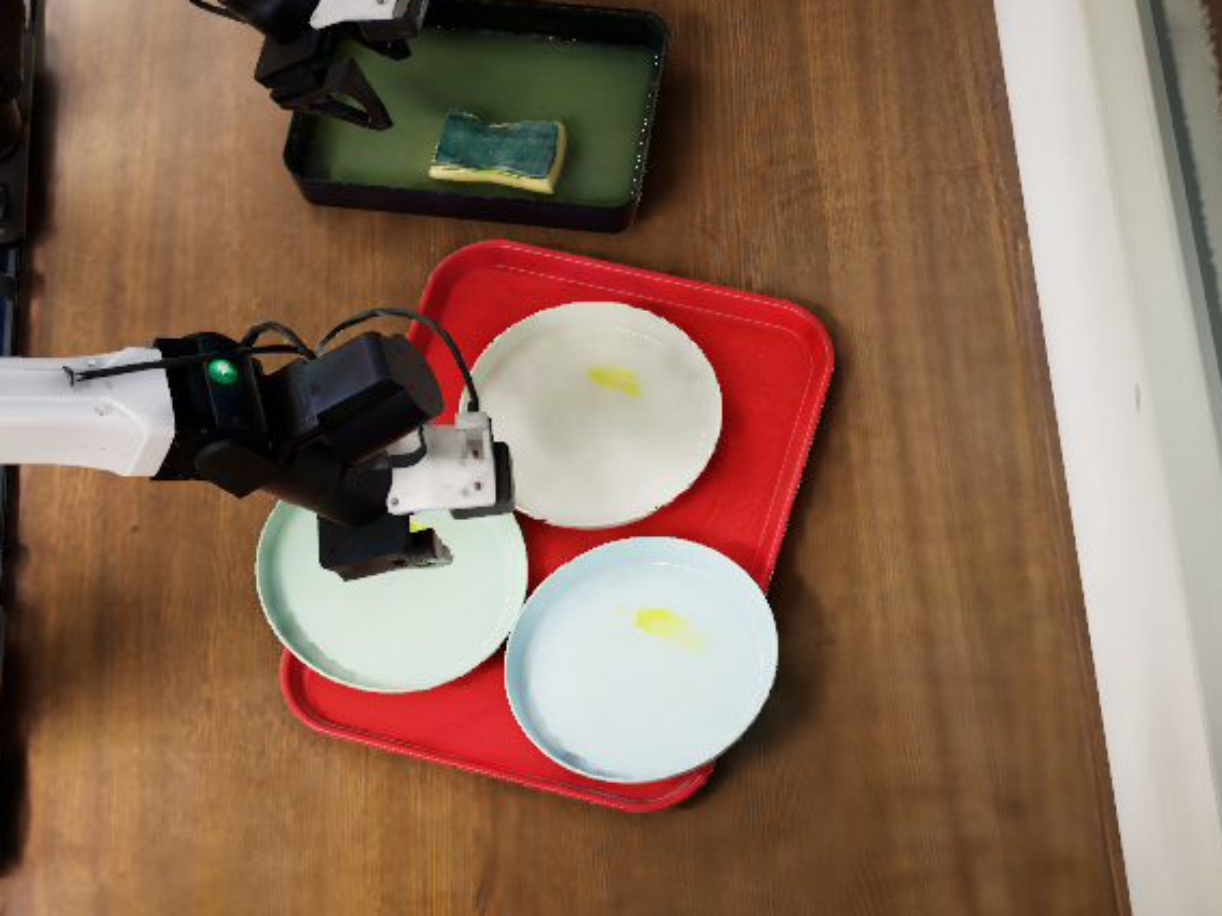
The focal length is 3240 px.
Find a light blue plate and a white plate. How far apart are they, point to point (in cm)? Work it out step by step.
Light blue plate: pixel (673, 667), depth ~ 215.8 cm
White plate: pixel (593, 395), depth ~ 229.2 cm
Difference in the image plane ~ 18.5 cm
Depth difference = 229.2 - 215.8 = 13.4 cm
Distance = sqrt(difference in the image plane**2 + depth difference**2) = sqrt(18.5**2 + 13.4**2) = 22.8 cm
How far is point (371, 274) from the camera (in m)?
2.366
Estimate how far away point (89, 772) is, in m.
2.154
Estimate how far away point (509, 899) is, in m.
2.090
